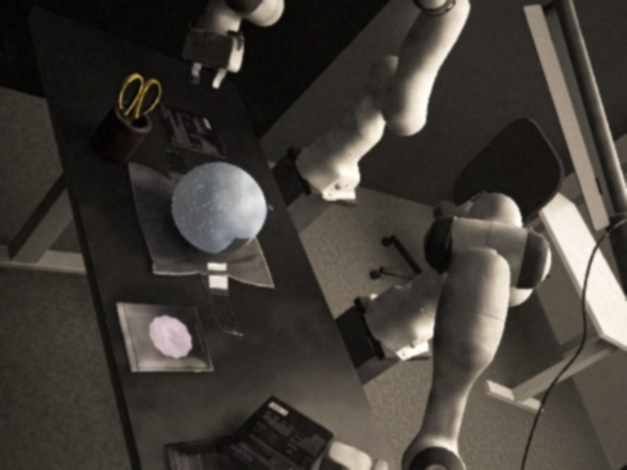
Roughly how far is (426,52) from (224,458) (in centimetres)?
102.6

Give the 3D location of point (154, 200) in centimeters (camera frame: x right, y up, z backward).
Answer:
(-33.0, 7.3, -138.7)

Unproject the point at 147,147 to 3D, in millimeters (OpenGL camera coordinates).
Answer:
(-369, 195, -1483)

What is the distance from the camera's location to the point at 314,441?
115.7 cm

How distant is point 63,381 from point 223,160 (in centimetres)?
84.2

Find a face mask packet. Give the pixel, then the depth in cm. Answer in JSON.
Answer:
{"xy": [180, 334], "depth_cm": 120.7}

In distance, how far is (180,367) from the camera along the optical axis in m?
1.17

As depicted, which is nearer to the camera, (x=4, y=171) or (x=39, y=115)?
(x=4, y=171)

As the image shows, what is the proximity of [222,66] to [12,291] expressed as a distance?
1003mm

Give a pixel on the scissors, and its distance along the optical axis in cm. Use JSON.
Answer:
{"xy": [140, 89], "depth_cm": 131.4}

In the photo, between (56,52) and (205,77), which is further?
(205,77)

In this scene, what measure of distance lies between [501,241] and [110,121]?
777 millimetres

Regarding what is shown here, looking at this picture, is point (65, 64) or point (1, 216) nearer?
point (65, 64)

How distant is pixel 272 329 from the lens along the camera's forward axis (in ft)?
4.59

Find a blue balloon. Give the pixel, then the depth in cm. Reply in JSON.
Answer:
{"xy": [222, 213], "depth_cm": 127.5}

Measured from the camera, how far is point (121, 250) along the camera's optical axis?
1245 mm

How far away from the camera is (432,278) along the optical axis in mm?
1532

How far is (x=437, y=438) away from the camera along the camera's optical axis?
3.688 ft

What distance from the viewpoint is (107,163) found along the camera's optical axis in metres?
1.36

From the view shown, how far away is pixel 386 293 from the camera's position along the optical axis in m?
1.65
